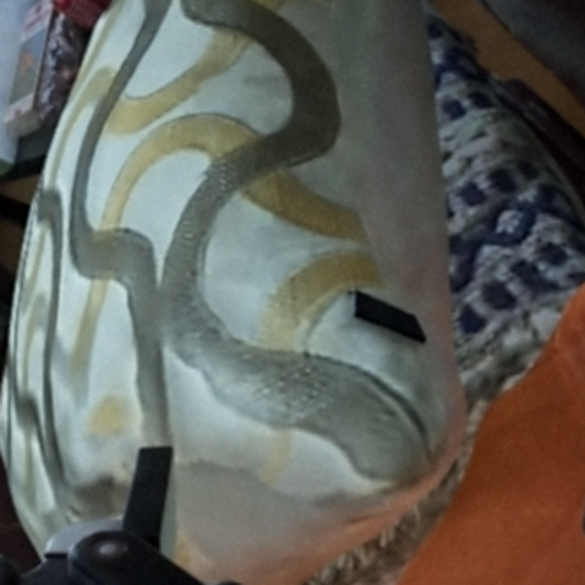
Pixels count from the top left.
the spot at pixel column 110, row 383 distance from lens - 307 millimetres
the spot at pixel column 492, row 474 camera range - 278 millimetres
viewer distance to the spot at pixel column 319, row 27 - 372 millimetres
